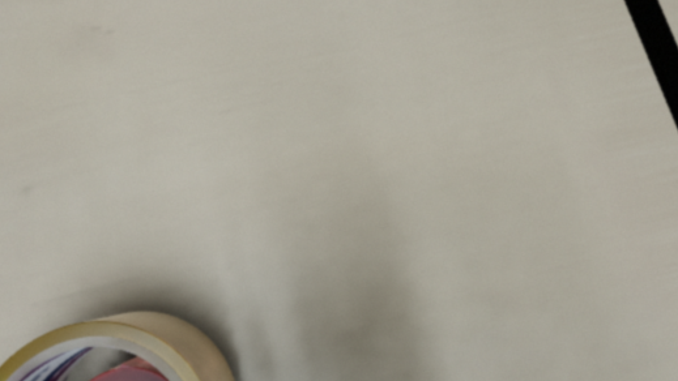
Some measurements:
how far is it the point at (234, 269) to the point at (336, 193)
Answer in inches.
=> 2.5
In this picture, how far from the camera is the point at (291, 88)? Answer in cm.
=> 21.7
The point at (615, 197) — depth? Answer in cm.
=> 21.9
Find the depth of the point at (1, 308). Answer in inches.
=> 7.1
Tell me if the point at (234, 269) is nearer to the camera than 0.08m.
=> no
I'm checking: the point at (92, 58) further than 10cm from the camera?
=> yes
